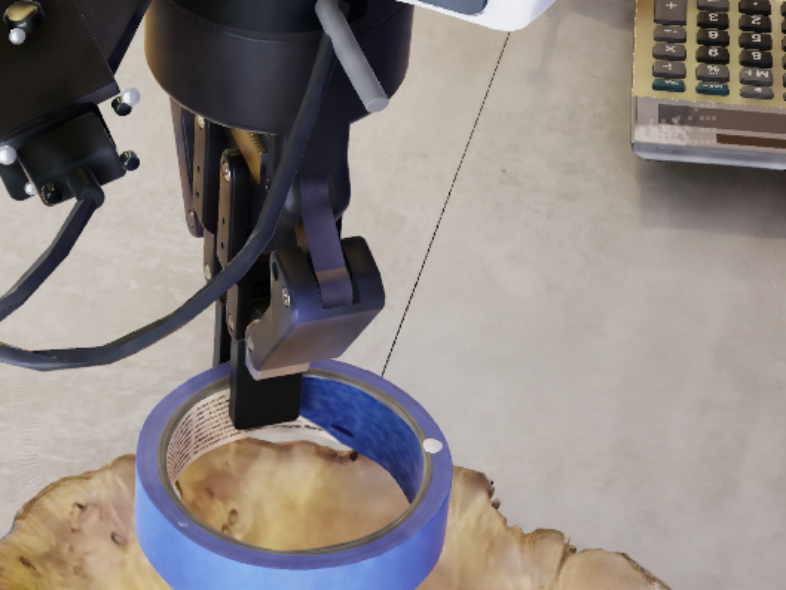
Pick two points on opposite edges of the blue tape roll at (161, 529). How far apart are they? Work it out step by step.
Actual span: about 9.3 cm
Edge pixels: (135, 495), (449, 495)
Span in the image = 449 - 135 = 314 px
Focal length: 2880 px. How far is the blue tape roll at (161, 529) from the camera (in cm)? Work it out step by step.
Depth = focal length * actual span / span in the image = 2880 * 9.3 / 314 = 85.3 cm
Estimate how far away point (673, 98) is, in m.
1.158
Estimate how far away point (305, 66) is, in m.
0.767
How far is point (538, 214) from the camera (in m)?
1.124
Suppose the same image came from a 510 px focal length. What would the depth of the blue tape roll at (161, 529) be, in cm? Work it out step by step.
Depth = focal length * actual span / span in the image = 510 * 9.3 / 314 = 15.1 cm
